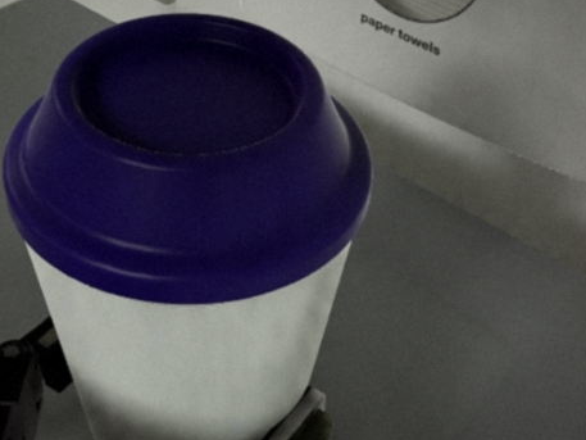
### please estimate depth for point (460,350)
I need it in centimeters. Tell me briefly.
Around 40.9 cm.

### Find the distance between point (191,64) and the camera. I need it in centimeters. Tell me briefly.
I'd say 24.9 cm.

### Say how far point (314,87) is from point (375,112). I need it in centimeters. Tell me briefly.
My estimate is 46.0 cm.

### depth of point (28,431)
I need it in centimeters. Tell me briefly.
It's 29.2 cm away.

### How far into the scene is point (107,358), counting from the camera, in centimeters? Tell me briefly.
Roughly 24.4 cm from the viewpoint.

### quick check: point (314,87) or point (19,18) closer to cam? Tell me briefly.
I'd say point (314,87).

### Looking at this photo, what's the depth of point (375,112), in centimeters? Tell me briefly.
68.9 cm from the camera.

